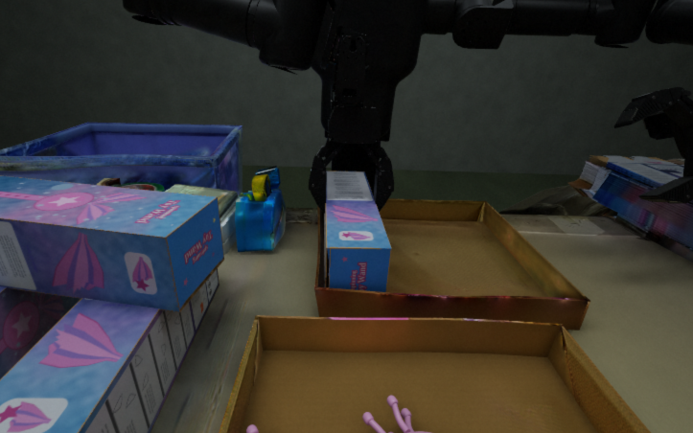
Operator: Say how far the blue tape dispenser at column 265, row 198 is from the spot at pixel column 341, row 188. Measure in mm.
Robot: 142
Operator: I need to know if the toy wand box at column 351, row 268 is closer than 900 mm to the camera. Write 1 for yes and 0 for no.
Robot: 1
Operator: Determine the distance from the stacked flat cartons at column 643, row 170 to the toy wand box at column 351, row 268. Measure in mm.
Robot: 825
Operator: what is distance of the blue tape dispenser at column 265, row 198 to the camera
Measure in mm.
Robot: 629
